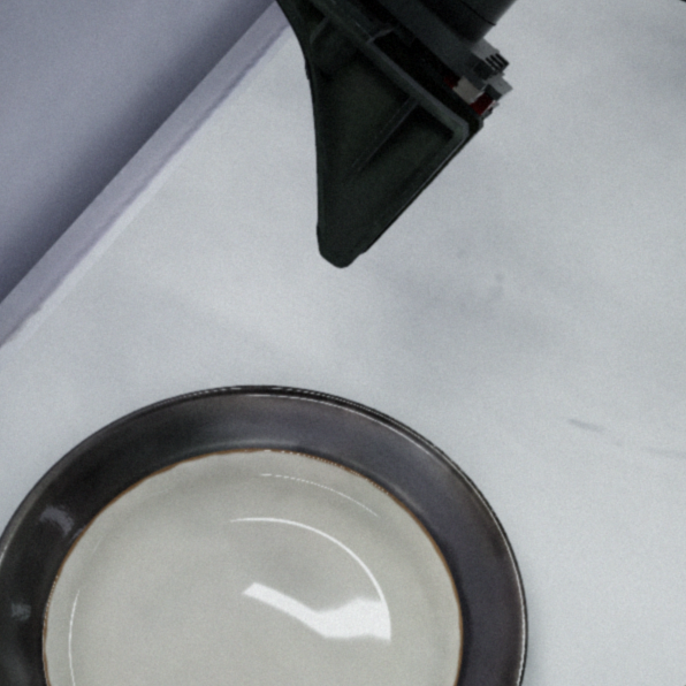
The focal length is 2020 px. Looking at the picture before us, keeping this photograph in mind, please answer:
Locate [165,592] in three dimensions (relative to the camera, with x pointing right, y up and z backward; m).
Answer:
(-0.077, -0.108, -0.877)

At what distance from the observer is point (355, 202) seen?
0.798 meters

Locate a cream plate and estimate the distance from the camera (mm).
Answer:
(220, 547), 889 mm

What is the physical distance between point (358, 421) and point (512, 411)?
0.269 ft

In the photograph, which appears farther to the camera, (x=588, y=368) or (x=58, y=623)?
(x=588, y=368)

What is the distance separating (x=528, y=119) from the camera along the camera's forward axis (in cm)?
103.6

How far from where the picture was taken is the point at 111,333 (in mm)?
958

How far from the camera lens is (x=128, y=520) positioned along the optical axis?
0.891 metres

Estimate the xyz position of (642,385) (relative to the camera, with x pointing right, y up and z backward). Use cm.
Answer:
(14.0, -2.0, -94.7)

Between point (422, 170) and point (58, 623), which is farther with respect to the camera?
point (58, 623)

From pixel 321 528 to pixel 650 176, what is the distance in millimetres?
264

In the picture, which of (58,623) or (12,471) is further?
(12,471)

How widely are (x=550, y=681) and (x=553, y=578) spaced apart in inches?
1.93

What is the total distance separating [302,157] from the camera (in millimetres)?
1019

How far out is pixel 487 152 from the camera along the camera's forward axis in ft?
3.356

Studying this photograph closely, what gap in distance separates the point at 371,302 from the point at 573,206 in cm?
11.8

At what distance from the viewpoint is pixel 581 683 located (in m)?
0.863

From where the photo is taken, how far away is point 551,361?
953 millimetres
